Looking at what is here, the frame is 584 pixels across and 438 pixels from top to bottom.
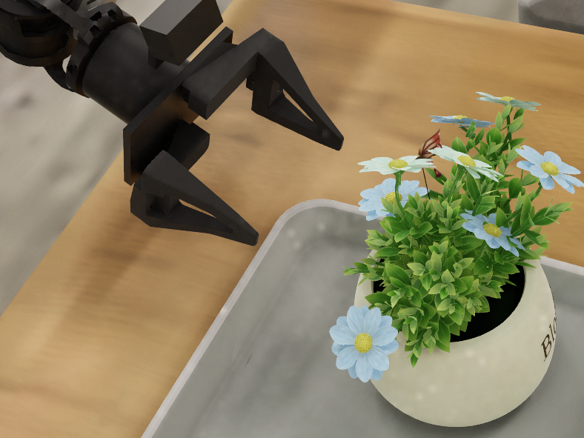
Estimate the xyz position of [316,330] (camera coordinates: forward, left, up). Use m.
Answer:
(0.790, -0.016, -0.072)

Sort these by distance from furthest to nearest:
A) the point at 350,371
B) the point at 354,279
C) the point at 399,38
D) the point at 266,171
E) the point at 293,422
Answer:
1. the point at 399,38
2. the point at 266,171
3. the point at 354,279
4. the point at 293,422
5. the point at 350,371

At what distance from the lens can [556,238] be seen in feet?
2.650

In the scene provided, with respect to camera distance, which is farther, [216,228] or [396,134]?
[396,134]

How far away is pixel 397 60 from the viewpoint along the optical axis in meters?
0.945

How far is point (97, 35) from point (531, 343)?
1.085 feet

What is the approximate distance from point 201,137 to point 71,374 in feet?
0.580

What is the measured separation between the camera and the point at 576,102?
883 millimetres

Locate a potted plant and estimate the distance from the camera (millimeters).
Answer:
(460, 311), 635 millimeters

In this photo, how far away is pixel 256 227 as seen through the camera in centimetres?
86.1

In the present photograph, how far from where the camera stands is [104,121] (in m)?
2.105

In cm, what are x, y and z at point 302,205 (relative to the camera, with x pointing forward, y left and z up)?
(83.4, -0.7, 0.9)

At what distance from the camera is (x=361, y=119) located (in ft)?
2.989

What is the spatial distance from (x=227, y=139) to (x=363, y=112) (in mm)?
104

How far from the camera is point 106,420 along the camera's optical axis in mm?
780

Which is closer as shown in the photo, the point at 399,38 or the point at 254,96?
the point at 254,96

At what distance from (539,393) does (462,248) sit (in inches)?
4.92

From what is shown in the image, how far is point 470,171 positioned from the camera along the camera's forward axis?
62.7 cm
